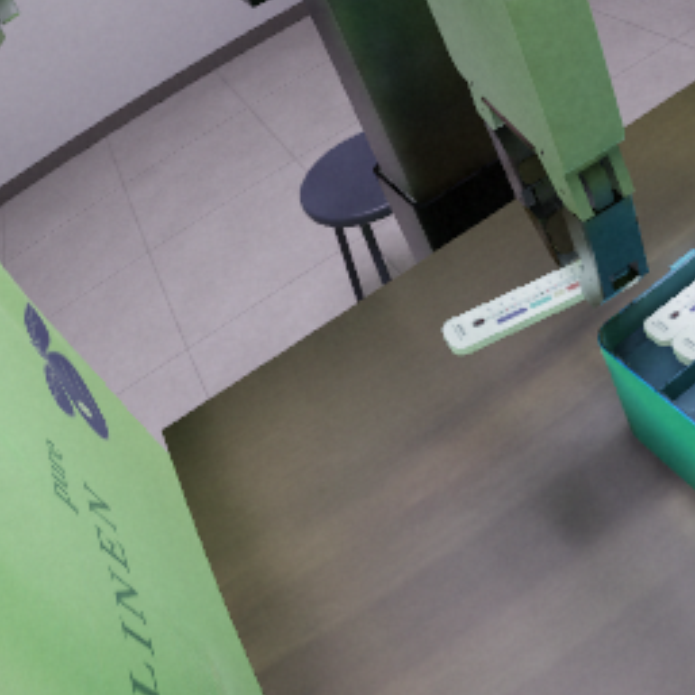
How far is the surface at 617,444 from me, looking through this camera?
68.5 centimeters
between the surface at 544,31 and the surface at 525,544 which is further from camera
the surface at 525,544
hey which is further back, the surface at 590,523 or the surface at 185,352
the surface at 185,352
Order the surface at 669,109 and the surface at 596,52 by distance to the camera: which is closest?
the surface at 596,52
